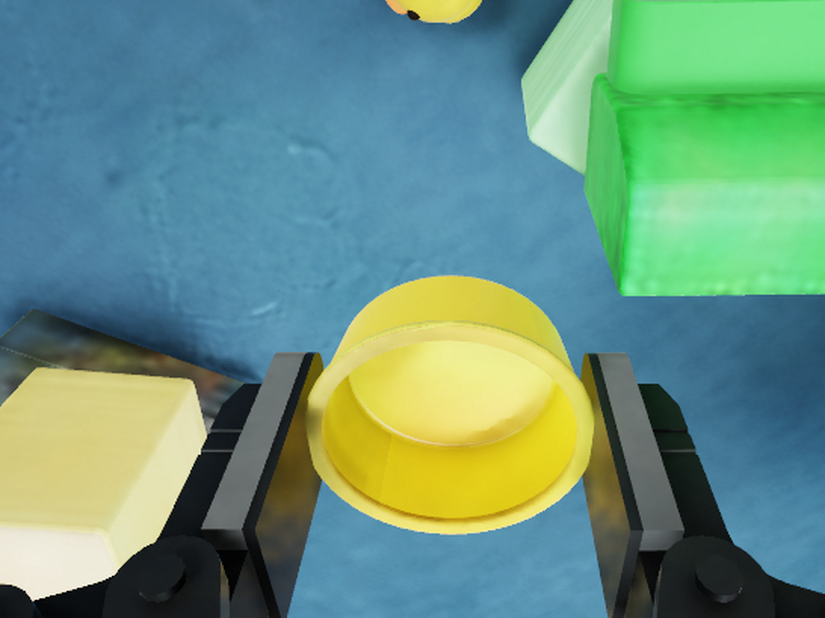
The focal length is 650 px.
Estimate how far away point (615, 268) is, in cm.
15.2
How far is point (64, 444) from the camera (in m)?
0.25
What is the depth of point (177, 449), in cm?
27.9
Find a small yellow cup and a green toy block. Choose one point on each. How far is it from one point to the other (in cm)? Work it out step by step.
Small yellow cup: pixel (473, 393), depth ≈ 12.1 cm
Green toy block: pixel (673, 180), depth ≈ 13.7 cm
Difference in the image plane ≈ 6.0 cm
Depth difference = 13.7 − 12.1 = 1.6 cm
Straight-line distance = √(difference in the image plane² + depth difference²) = √(6.0² + 1.6²) = 6.2 cm
